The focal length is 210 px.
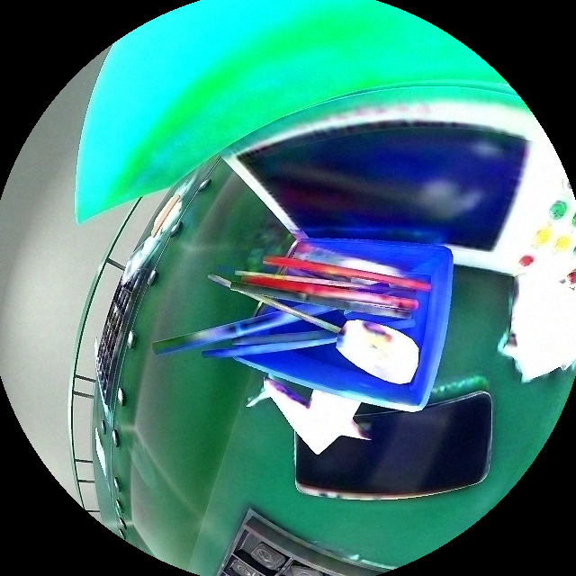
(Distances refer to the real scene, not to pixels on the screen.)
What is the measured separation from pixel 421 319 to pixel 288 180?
0.478ft

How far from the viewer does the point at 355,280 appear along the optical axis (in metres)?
0.187

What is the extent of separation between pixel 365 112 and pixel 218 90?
64mm

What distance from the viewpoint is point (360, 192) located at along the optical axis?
0.113m

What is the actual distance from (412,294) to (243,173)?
16.1cm

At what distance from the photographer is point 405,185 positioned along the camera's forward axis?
9.3 cm

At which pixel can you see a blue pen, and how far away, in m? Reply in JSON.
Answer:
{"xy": [265, 348], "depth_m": 0.147}

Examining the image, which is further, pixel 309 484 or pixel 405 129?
pixel 309 484

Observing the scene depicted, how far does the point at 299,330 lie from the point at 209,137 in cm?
17.3

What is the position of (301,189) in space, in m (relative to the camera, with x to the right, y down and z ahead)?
(0.009, -0.067, 0.129)

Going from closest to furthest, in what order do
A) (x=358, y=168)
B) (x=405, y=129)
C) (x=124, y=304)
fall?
(x=405, y=129), (x=358, y=168), (x=124, y=304)

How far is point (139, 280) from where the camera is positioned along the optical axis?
508 mm

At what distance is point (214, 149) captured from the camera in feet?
0.304

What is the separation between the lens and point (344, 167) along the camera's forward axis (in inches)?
3.91

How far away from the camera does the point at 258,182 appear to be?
0.134 metres

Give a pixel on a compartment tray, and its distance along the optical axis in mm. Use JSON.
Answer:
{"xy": [121, 305], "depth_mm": 552}

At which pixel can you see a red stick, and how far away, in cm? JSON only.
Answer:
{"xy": [277, 276], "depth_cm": 15.6}

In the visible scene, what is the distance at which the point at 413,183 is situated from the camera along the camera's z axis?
89 mm

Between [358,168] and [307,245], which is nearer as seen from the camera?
[358,168]

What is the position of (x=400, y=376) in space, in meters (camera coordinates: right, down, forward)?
(0.066, 0.052, 0.102)
